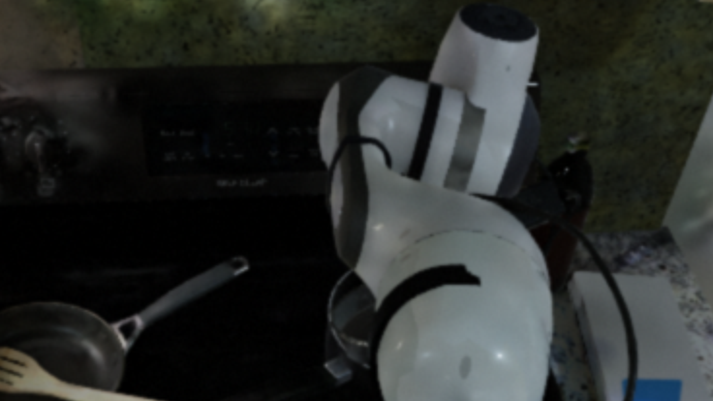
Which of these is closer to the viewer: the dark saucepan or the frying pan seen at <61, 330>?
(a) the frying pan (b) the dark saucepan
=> (b)
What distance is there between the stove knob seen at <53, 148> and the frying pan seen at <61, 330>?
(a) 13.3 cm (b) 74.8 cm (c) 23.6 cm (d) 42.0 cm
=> (c)
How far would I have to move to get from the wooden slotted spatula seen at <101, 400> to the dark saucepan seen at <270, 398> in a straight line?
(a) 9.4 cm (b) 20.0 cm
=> (b)
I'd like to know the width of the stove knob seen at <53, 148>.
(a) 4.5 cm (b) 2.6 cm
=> (a)
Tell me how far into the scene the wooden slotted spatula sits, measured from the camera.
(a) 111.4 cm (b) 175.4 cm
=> (a)
